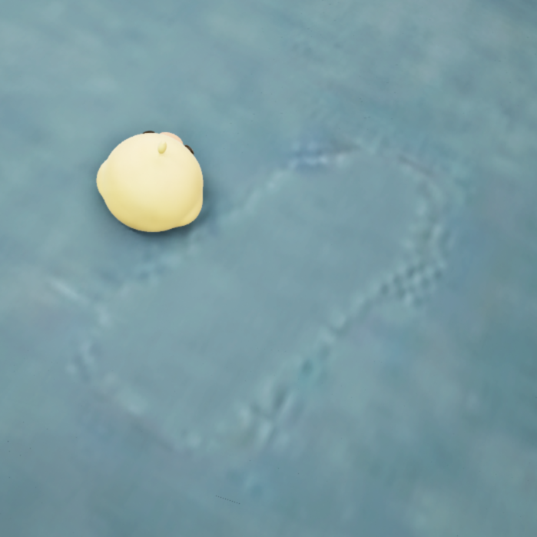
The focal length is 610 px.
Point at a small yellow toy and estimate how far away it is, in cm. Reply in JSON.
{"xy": [135, 189], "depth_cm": 18.9}
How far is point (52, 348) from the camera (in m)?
0.19
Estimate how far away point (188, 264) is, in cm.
20.9
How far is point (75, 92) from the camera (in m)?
0.23
